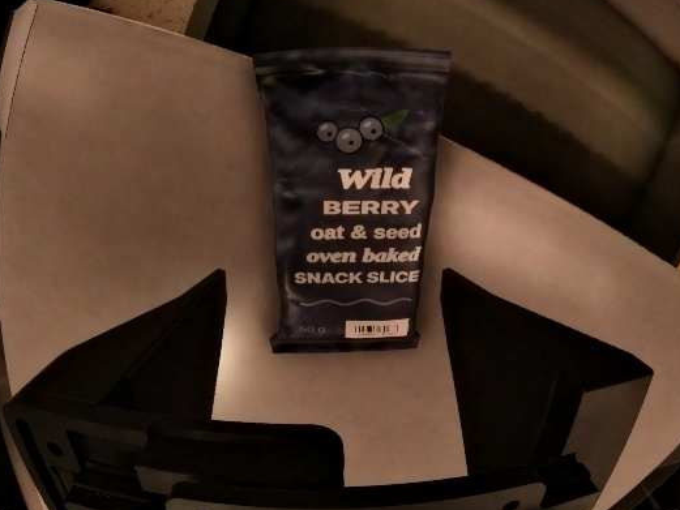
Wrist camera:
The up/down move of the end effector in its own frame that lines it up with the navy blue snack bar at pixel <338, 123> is 2.2 inches up.
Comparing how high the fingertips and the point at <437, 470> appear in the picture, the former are higher.
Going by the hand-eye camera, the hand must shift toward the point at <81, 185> up.
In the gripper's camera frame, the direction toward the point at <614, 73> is up.
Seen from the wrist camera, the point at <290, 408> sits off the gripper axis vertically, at 3.6 inches down.
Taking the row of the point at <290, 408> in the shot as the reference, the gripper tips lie above it.
